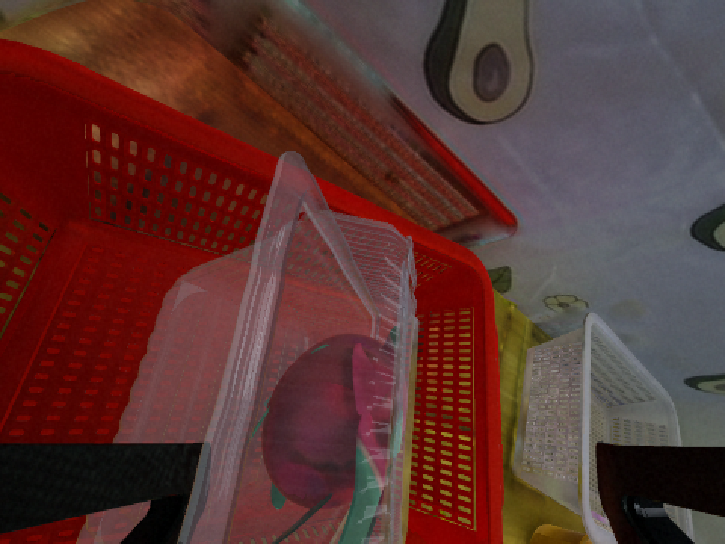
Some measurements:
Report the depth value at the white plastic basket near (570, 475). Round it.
In camera coordinates, the white plastic basket near (570, 475) has a depth of 12in.
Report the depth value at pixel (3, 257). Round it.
In camera coordinates, pixel (3, 257) has a depth of 7in.
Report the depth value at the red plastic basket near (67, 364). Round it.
In camera coordinates, the red plastic basket near (67, 364) has a depth of 8in.
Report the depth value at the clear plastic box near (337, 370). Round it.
In camera coordinates, the clear plastic box near (337, 370) has a depth of 3in.
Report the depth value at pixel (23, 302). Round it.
In camera coordinates, pixel (23, 302) has a depth of 8in.
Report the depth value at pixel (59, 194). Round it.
In camera coordinates, pixel (59, 194) has a depth of 8in.
